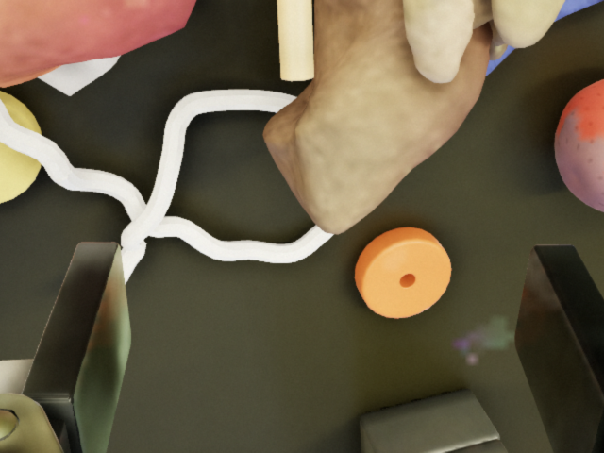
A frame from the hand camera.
What depth would a depth sensor at the camera report for the thin wooden stick seen at x=301, y=46? Give it in inches.
Answer: ~7.2 inches.
What depth would a depth sensor at the camera report for the grey block seen at x=470, y=421? Give it in inches.
Answer: ~13.8 inches.
What depth would a depth sensor at the camera report for the orange disc seen at x=408, y=283? Give it in inches.
Answer: ~12.6 inches.
What depth would a depth sensor at the camera report for the surface at x=91, y=185? Give it in inches.
Answer: ~10.3 inches.
